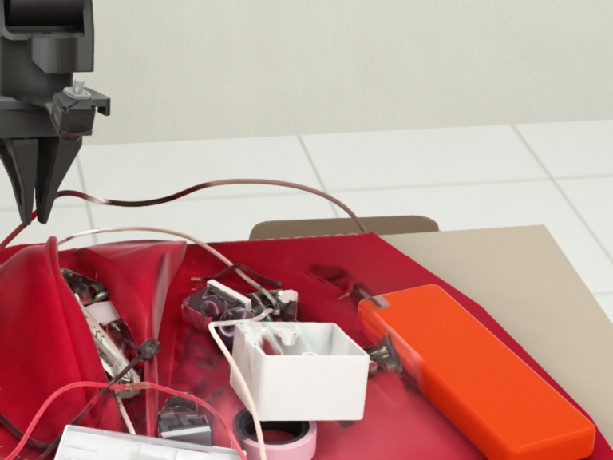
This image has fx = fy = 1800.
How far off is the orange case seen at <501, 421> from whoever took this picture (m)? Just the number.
1.26
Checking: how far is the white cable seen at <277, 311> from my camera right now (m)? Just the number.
1.39
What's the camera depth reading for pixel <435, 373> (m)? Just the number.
1.32
